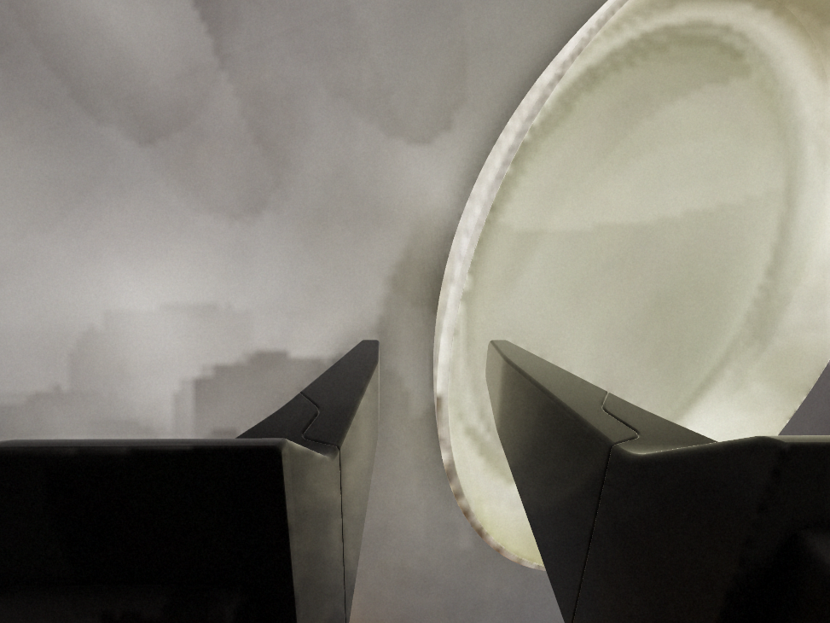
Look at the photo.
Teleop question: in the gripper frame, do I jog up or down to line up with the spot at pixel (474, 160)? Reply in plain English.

To aim directly at the spot at pixel (474, 160), the end effector must shift, in its own frame, up.

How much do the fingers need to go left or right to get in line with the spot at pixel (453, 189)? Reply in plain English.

Lining my fingers up with the spot at pixel (453, 189) takes a sideways move of 0.6 centimeters to the right.

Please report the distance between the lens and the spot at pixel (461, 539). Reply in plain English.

The range from the camera to the spot at pixel (461, 539) is 17.1 centimeters.

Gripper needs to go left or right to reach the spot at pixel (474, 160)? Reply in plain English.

Relative to the end effector, the spot at pixel (474, 160) falls on the right.

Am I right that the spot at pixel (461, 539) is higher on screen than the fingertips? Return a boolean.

False.

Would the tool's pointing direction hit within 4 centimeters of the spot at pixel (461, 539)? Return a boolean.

False

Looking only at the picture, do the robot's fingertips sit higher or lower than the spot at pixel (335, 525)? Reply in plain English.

The robot's fingertips are higher in the picture.

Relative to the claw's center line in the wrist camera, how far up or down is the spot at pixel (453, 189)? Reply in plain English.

The up/down offset of the spot at pixel (453, 189) from the tool axis, in the tool frame, is 3.8 centimeters up.

